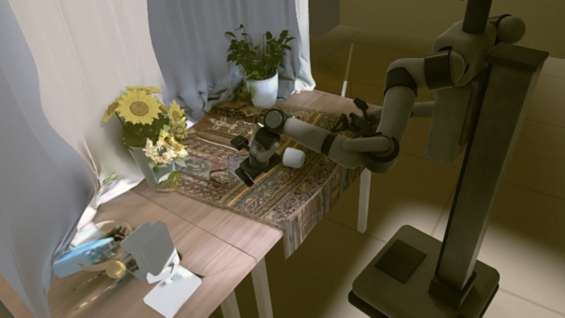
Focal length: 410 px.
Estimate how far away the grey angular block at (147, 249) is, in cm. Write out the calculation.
Physical span ≈ 13.9 cm
Edges: (136, 229), (160, 272)
Apparent span = √((160 − 136)² + (272 − 229)²) = 49 px
Depth = focal length × physical span / apparent span = 410 × 13.9 / 49 = 116.3 cm
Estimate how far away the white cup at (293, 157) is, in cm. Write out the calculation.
Physical span ≈ 8.2 cm
Edges: (283, 155), (304, 160)
Apparent span = √((304 − 283)² + (160 − 155)²) = 22 px
Depth = focal length × physical span / apparent span = 410 × 8.2 / 22 = 152.8 cm
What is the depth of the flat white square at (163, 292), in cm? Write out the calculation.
Physical span ≈ 14.2 cm
Edges: (153, 308), (182, 266)
Apparent span = √((182 − 153)² + (308 − 266)²) = 51 px
Depth = focal length × physical span / apparent span = 410 × 14.2 / 51 = 114.2 cm
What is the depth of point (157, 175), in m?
1.440
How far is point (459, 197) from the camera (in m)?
1.380
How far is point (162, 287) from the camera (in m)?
1.145
